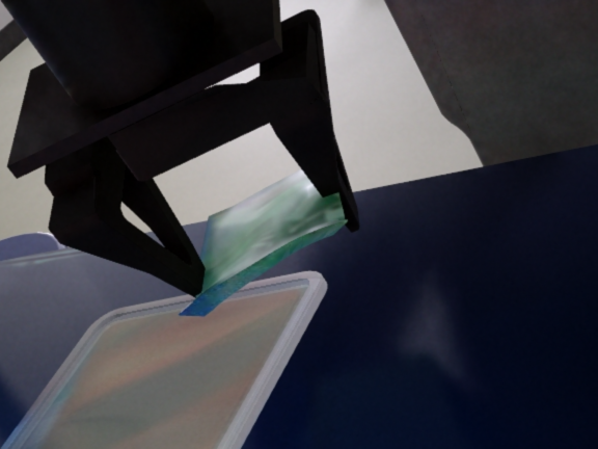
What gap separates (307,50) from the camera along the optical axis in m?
0.46

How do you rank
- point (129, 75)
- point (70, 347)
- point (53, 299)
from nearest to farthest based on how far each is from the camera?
point (129, 75)
point (70, 347)
point (53, 299)

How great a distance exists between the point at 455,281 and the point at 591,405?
11.2cm

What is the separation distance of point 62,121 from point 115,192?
0.04 metres

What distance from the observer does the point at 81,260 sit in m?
0.73

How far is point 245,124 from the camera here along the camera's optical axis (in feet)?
1.47

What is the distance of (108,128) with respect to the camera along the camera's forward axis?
446mm

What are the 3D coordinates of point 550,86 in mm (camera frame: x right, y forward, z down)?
(140, 755, -77)

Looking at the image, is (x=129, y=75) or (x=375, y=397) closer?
(x=129, y=75)

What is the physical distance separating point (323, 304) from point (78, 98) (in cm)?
15.9

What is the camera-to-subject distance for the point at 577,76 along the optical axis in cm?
74.4

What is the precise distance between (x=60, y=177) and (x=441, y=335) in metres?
0.15

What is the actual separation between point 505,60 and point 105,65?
36.8cm

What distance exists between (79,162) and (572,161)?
0.684ft

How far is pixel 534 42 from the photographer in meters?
0.74

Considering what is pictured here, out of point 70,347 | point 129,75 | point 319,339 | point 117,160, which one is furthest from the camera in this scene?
point 70,347

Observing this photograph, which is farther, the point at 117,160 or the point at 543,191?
the point at 543,191

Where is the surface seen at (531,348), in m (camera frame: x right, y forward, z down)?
(0.080, 0.469, 0.043)

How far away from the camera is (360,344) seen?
0.52 meters

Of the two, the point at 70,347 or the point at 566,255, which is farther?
the point at 70,347

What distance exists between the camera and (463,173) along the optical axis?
0.60m

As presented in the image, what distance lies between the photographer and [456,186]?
0.59 metres

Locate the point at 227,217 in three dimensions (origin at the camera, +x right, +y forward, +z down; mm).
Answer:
(-29, 559, -3)
